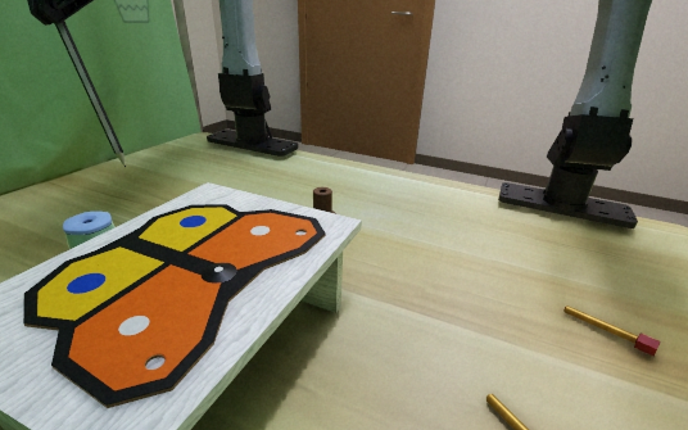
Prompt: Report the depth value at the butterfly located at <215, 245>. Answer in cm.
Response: 30.1 centimeters

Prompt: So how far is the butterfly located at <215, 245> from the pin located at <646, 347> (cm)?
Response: 40.0 centimeters

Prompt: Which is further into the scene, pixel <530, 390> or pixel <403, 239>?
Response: pixel <403, 239>

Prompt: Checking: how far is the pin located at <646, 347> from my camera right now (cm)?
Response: 33.5 centimeters

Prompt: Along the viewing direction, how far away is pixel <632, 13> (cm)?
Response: 47.0 centimeters

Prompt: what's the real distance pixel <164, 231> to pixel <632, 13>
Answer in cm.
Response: 60.7 centimeters

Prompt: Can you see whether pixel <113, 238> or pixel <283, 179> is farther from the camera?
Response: pixel <283, 179>

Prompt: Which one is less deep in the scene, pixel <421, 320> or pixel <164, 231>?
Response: pixel <164, 231>

